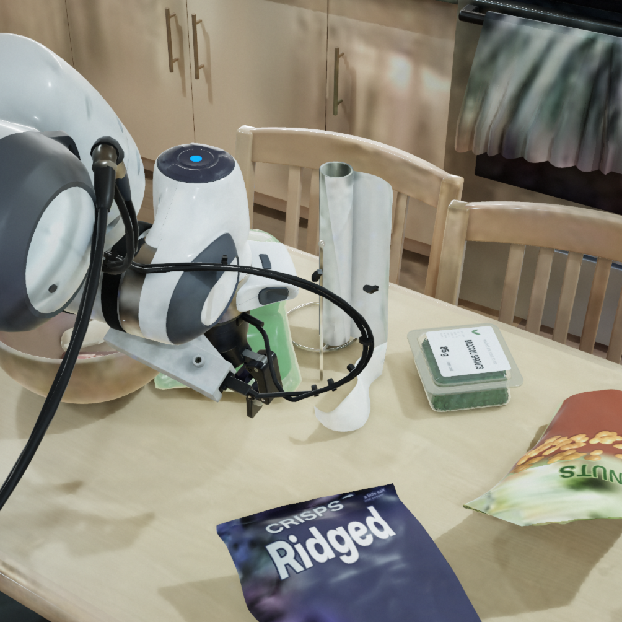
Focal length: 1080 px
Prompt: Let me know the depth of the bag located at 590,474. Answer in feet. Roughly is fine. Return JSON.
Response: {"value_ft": 4}

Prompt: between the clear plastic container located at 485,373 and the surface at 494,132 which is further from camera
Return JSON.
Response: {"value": "surface at 494,132"}

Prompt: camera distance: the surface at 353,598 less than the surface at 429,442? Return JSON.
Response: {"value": true}

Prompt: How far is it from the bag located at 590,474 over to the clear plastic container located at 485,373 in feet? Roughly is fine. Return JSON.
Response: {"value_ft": 1}

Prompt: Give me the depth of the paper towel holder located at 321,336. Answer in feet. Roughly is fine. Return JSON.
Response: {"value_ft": 5}

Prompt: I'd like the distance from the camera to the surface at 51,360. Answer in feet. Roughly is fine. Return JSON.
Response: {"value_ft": 4}

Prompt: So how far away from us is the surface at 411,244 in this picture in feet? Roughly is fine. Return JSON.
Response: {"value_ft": 10}

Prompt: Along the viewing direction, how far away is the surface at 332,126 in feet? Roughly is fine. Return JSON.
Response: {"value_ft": 10}

